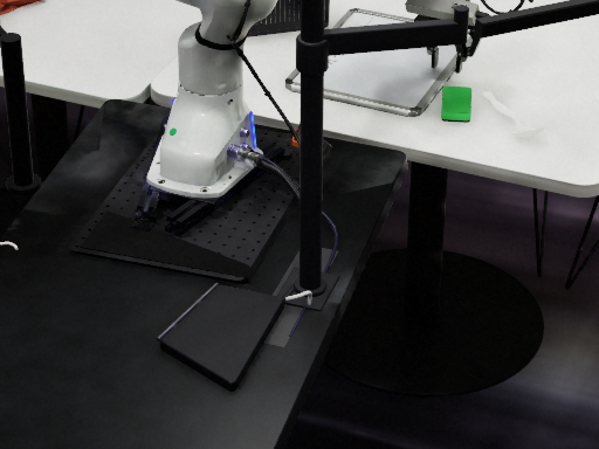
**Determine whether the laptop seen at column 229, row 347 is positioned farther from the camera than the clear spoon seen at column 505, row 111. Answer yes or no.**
No

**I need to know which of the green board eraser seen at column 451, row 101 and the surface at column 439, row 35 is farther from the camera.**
The green board eraser seen at column 451, row 101 lies farther out.

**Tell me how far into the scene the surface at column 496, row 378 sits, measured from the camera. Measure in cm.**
384 centimeters, roughly.

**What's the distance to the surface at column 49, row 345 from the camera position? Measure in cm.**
Depth: 268 centimeters.

